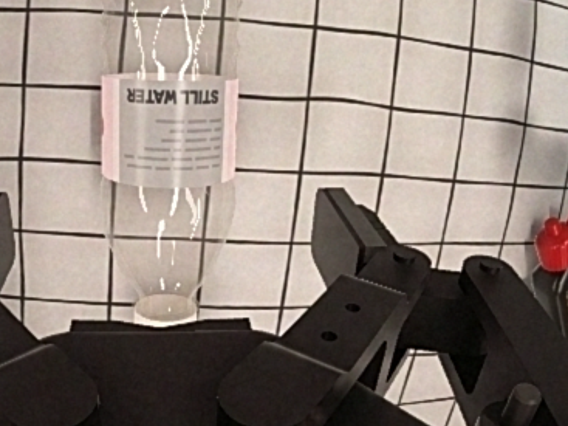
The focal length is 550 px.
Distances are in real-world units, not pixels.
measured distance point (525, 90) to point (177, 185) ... 22 cm
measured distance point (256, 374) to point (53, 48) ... 22 cm
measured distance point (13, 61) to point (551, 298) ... 35 cm
